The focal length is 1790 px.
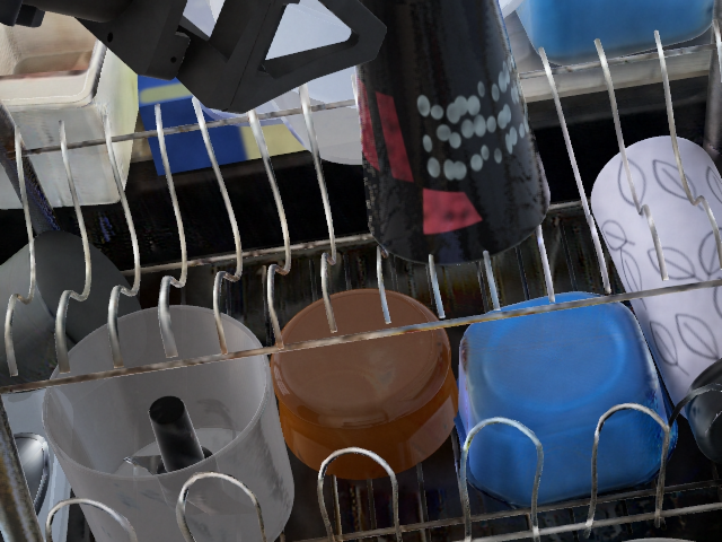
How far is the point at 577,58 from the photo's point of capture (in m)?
1.04

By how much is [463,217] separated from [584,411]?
13.7 centimetres

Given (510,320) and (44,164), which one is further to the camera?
(44,164)

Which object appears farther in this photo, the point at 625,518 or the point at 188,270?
the point at 188,270

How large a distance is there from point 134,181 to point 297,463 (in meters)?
0.20

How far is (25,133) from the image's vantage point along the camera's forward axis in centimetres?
97.5

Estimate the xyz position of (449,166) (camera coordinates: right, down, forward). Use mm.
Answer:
(38, -45, 769)

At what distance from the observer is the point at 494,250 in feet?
2.61

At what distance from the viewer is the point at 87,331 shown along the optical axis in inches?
36.97

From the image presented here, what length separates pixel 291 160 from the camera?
104.1 cm

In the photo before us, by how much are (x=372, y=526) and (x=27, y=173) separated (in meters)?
0.26

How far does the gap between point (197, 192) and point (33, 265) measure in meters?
0.20

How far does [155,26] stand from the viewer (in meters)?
0.65

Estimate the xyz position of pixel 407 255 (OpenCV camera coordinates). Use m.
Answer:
(0.021, -0.007, 0.803)

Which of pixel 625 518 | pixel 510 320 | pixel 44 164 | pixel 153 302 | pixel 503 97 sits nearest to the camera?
pixel 503 97

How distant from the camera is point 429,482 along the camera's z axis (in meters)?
0.94

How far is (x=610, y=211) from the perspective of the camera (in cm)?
95.5

